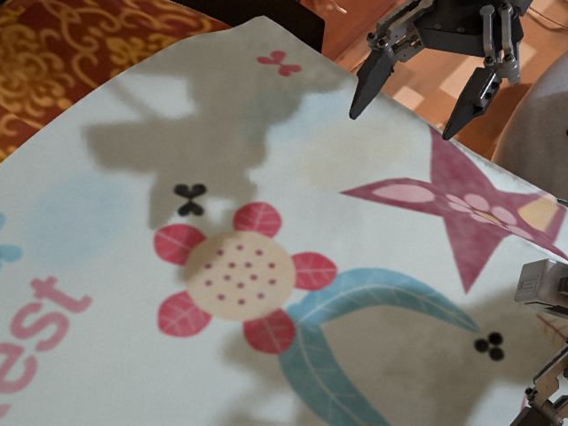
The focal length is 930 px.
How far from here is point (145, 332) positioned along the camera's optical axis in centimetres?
76.0

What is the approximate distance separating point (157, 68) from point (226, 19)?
15.73 inches

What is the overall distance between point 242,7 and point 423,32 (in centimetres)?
63.2

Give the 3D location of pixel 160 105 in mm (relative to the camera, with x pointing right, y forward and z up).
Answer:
(-119, 894, 104)

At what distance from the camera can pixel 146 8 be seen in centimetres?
101.9

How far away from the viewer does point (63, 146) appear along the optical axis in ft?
2.794

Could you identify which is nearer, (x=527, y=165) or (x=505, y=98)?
(x=527, y=165)

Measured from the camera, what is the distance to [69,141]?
856 mm

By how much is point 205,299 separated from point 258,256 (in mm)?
64

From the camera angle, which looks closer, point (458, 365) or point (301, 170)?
point (458, 365)

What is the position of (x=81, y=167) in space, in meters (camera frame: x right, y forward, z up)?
(-0.184, 0.842, 0.041)

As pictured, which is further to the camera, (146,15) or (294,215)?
(146,15)

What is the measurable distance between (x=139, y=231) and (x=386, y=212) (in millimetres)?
227

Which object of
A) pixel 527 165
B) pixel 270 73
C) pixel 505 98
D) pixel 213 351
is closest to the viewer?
pixel 213 351

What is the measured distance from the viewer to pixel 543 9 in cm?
184.5

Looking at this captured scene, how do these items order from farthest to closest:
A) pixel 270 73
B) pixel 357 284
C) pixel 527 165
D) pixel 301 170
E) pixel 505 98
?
pixel 505 98 → pixel 527 165 → pixel 270 73 → pixel 301 170 → pixel 357 284

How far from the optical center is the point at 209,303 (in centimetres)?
78.3

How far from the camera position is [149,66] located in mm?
920

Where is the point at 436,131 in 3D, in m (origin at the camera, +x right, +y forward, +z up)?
(0.152, 0.936, 0.081)

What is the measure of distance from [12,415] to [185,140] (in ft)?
0.990

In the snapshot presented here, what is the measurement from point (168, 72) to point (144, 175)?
128 millimetres

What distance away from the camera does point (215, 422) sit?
2.380 feet

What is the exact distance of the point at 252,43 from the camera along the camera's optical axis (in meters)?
0.957
